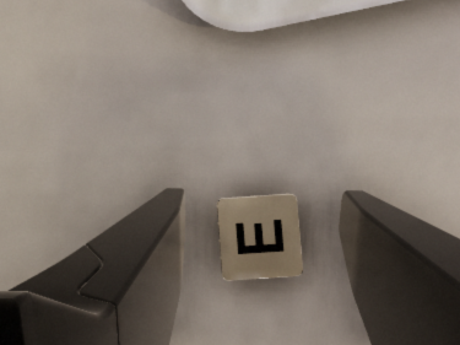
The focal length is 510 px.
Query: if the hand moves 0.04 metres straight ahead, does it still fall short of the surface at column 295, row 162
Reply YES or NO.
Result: NO
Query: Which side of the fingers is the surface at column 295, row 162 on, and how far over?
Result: Around 0.010 metres to the right.
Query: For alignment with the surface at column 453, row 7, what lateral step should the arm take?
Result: Just about 0.050 metres to the right.
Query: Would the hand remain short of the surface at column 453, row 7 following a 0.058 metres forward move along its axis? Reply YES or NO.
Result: NO
